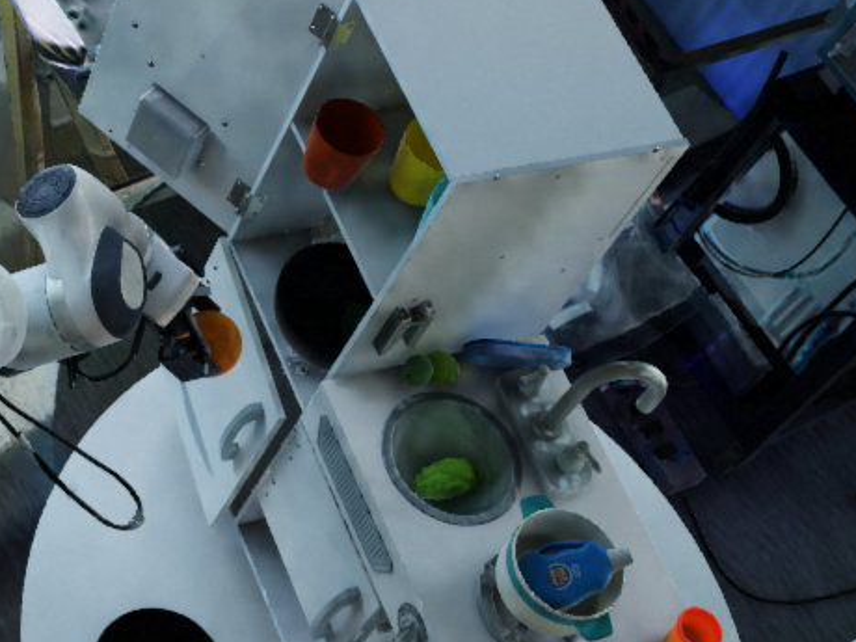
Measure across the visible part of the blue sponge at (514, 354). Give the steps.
Real span ≈ 12.3 cm
Edges: (461, 349), (571, 360)
Span in pixels = √((571 − 461)² + (360 − 349)²) = 111 px
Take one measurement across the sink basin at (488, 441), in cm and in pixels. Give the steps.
Real span ≈ 16.6 cm
Edges: (398, 405), (506, 513)
Span in pixels = √((506 − 398)² + (513 − 405)²) = 153 px
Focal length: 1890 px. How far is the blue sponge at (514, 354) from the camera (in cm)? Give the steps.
Depth = focal length × real span / span in pixels = 1890 × 12.3 / 111 = 209.4 cm
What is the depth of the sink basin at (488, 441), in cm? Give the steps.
Depth = focal length × real span / span in pixels = 1890 × 16.6 / 153 = 205.1 cm
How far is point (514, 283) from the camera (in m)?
2.067
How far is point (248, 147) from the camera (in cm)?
218.8
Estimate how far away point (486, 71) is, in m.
1.909
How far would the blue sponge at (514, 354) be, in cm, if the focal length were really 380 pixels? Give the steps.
Depth = focal length × real span / span in pixels = 380 × 12.3 / 111 = 42.1 cm
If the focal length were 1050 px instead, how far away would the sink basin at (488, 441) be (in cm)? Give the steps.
Depth = focal length × real span / span in pixels = 1050 × 16.6 / 153 = 113.9 cm
